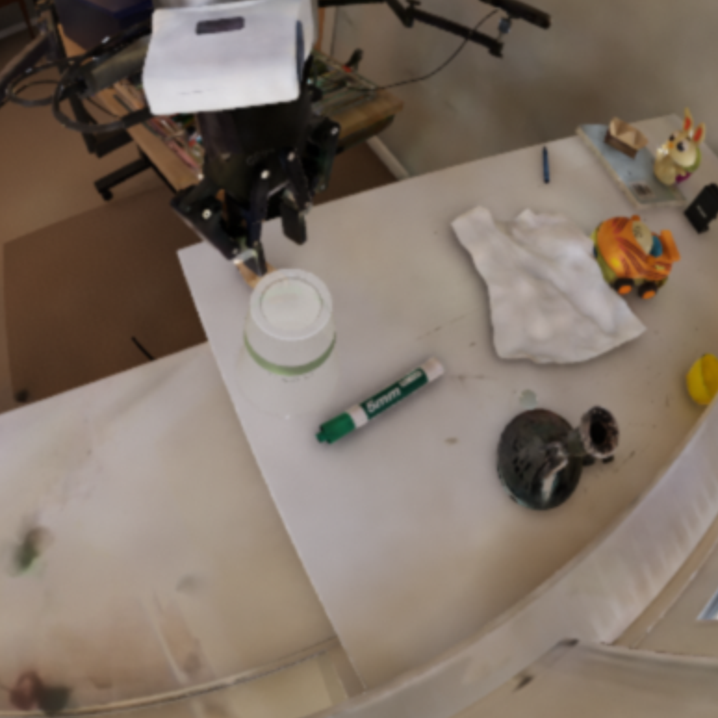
(1) Would the dark metal holder seen at column 542, row 479 be farther from the viewpoint than the white crumpled sheet seen at column 540, row 314? (Y/N)
Solution: N
(2) Figure out whether the black clamp seen at column 700, row 212 or the spot at pixel column 177, row 15 is nearer the camera. Reply in plain English.
Solution: The spot at pixel column 177, row 15 is closest.
(3) Give the depth of the marker seen at column 373, row 409 relative to the camera. Reply in plain English.
Solution: The depth is 0.349 meters.
